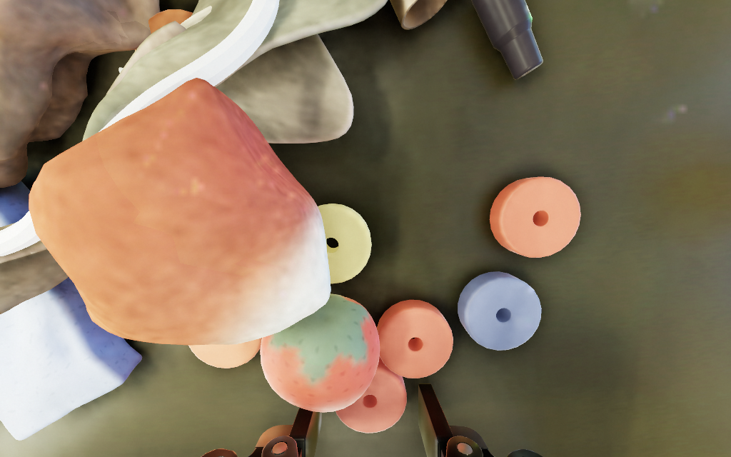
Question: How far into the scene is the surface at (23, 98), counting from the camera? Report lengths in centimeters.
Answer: ~9 centimeters.

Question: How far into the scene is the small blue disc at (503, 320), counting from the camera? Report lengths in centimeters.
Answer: ~13 centimeters.

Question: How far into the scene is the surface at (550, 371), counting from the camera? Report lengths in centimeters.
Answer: ~14 centimeters.

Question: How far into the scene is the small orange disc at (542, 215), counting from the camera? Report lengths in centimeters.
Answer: ~12 centimeters.

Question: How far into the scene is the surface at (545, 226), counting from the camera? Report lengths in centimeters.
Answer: ~12 centimeters.

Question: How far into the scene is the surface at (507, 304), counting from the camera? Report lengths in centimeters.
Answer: ~12 centimeters.

